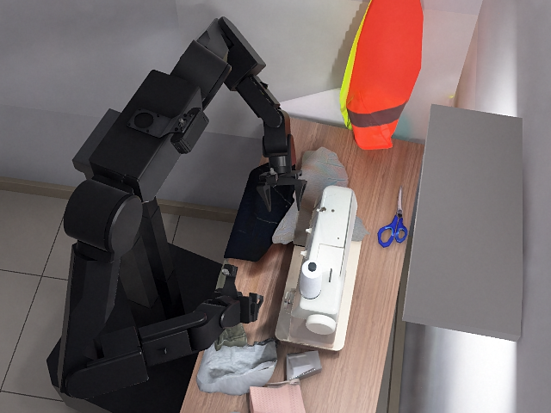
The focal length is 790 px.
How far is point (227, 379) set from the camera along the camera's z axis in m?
1.94

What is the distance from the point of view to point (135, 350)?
1.64m

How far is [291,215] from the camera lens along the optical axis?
2162 millimetres

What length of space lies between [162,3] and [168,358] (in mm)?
1011

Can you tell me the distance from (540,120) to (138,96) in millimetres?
809

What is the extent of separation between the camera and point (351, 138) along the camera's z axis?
2.38 metres

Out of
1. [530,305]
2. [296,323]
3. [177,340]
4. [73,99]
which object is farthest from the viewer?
[73,99]

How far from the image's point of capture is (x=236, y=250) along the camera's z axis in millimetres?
2152

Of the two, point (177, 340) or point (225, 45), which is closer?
point (177, 340)

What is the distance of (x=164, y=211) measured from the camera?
309.2cm

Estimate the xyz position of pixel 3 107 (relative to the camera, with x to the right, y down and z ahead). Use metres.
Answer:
(-0.941, -0.340, 2.722)

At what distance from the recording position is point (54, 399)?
2.70 meters

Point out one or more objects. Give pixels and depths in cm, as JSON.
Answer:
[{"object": "grey box", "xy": [302, 364], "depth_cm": 196.4}, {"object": "orange safety vest", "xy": [379, 111], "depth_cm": 215.8}, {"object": "blue handled scissors", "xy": [399, 203], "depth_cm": 224.7}, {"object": "white thread cone", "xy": [312, 278], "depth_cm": 171.0}, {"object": "white sewing machine", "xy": [337, 261], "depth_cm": 185.3}]

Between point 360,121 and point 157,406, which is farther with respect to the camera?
point 157,406

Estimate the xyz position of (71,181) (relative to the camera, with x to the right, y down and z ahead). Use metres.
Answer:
(-0.794, -0.099, 3.059)

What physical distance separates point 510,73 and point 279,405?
0.95 metres

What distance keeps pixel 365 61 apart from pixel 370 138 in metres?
0.28

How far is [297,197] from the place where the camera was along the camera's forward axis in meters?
2.03
